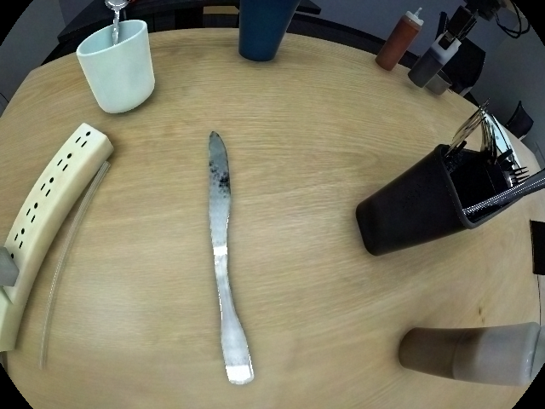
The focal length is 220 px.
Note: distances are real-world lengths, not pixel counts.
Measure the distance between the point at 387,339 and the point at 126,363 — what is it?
0.236 metres

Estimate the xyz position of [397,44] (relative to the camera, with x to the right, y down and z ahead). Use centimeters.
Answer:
(25.9, -33.2, 31.2)

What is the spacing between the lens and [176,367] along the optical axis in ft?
0.401

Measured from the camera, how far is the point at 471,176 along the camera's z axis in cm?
14.5

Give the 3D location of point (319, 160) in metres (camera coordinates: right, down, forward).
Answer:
(0.050, -0.047, 0.224)

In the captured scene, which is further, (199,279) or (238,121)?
(238,121)

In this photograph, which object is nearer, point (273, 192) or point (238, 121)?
point (273, 192)

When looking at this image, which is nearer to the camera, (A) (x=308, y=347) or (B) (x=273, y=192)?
(A) (x=308, y=347)

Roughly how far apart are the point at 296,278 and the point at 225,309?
0.208 ft

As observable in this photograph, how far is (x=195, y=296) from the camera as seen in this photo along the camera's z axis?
0.488ft

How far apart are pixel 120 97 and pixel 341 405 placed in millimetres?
372

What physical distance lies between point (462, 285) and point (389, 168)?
8.01 inches

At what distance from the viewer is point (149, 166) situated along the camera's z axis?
0.180 m

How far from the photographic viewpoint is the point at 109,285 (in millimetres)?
133

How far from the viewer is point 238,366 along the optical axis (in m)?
0.132

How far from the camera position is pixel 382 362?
6.03 inches

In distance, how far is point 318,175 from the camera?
216 millimetres
